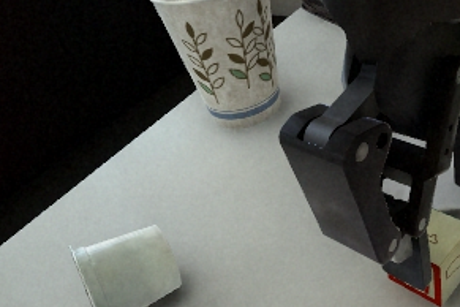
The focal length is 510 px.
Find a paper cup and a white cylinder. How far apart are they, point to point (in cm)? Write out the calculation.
Paper cup: at (206, 27), depth ≈ 33.9 cm
White cylinder: at (150, 265), depth ≈ 25.8 cm
Offset in the image plane ≈ 14.0 cm
Depth offset = 33.9 − 25.8 = 8.1 cm
Straight-line distance = √(offset in the image plane² + depth offset²) = √(14.0² + 8.1²) = 16.2 cm
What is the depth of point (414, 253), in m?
0.203
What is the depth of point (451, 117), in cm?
17.1
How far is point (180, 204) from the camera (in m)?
0.343
